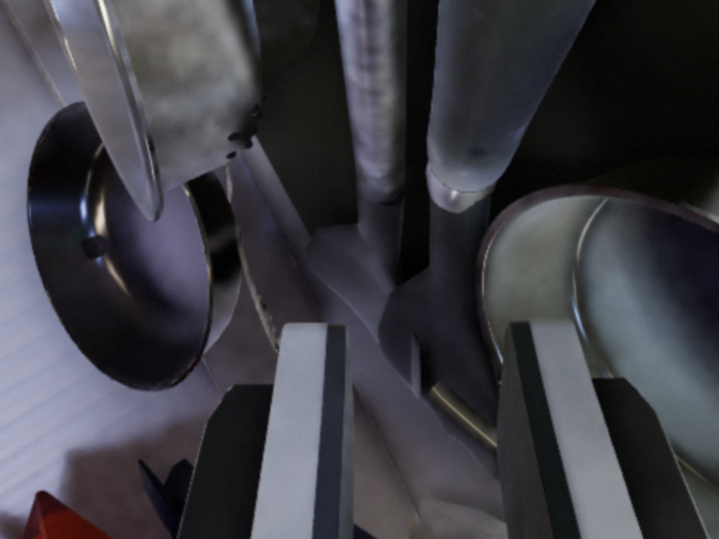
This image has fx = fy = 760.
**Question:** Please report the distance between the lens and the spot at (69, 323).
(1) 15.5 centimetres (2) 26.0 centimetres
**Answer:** 2

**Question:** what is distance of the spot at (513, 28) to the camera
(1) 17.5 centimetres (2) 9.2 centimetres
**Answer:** 2

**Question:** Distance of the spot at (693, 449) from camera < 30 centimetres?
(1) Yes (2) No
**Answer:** 1

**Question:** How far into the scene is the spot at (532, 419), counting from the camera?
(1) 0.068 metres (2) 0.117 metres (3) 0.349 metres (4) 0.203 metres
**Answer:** 1

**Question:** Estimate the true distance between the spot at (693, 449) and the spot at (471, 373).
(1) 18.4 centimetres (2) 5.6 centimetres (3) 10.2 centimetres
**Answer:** 2

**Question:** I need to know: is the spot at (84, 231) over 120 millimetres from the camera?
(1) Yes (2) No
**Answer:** 1

